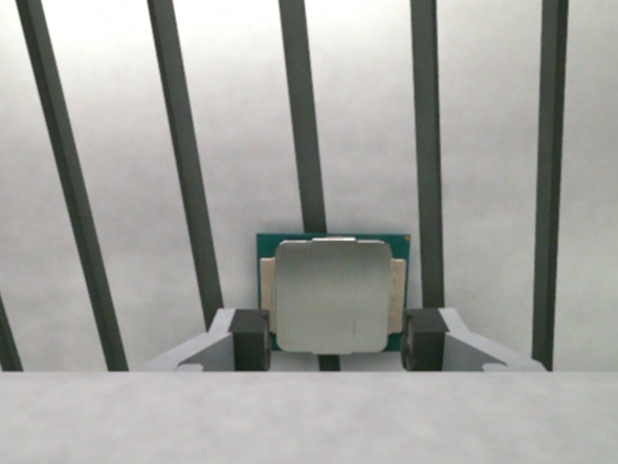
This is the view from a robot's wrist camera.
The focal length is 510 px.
[request] How far is the spot at pixel (318, 336) from me, looking through this camera? Measure in centimeters. Leave out the unit.
[reply] 18.2
[request] Is the spot at pixel (503, 325) more in the foreground than the spot at pixel (67, 53)? True or false?
[reply] False.
[request] depth of the spot at pixel (278, 186)
Measure in centimeters. Leave out the unit.
[reply] 17.2
[request] What distance separates the cpu at (367, 295) from the camera? Measure in centimeters. Leave out the unit.
[reply] 17.7
[request] For this photo, is the spot at pixel (300, 193) or the spot at pixel (1, 388) closer to the camera?
[reply] spot at pixel (1, 388)
[request] The spot at pixel (529, 194) — depth? Measure in centimeters. Leave out the unit.
[reply] 17.2
[request] Tell me how far it is between the spot at pixel (1, 388) and the cpu at (367, 295). Measure in centimeters. Leave out the unit.
[reply] 11.4
